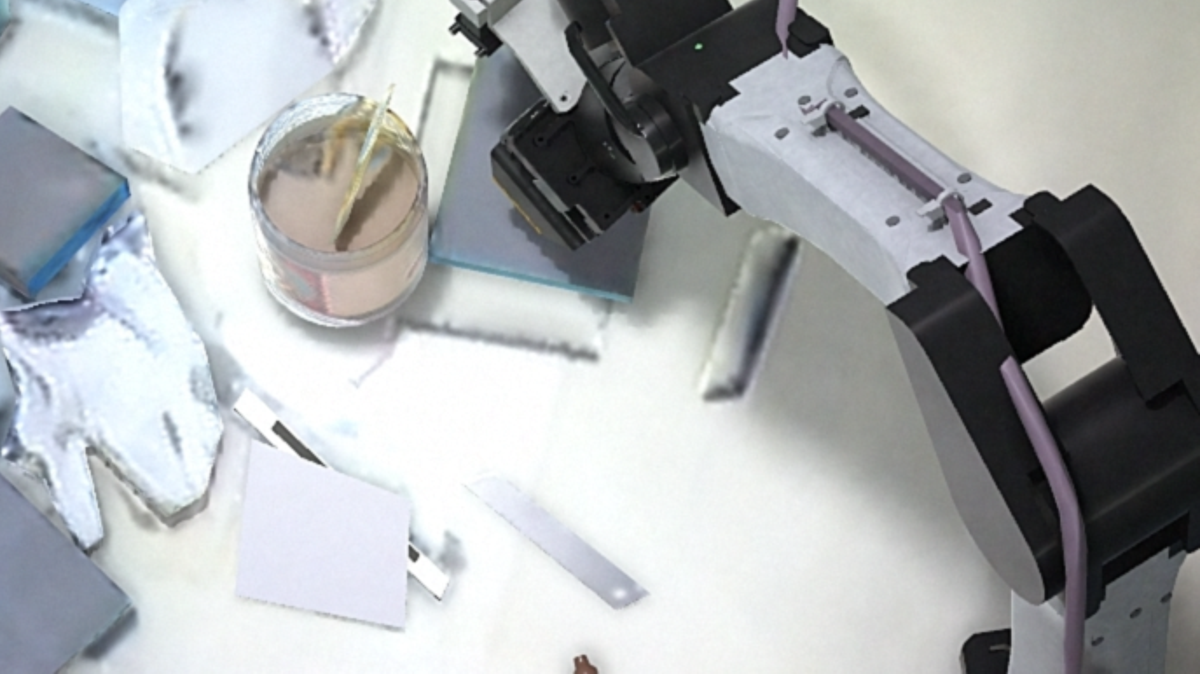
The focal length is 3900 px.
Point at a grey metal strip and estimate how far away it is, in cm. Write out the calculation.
Position in the image: (594, 573)
Edges: (476, 476), (633, 602)
Size in pixels = sqrt((633 - 476)**2 + (602 - 476)**2) = 201 px
Actual size ~ 9.3 cm
Depth = focal length * actual size / size in pixels = 3900 * 9.3 / 201 = 180.4 cm
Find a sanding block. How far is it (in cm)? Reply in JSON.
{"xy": [20, 175], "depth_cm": 182.8}
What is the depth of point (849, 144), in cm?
148.7
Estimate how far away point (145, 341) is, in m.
1.810
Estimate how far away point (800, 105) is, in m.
1.519
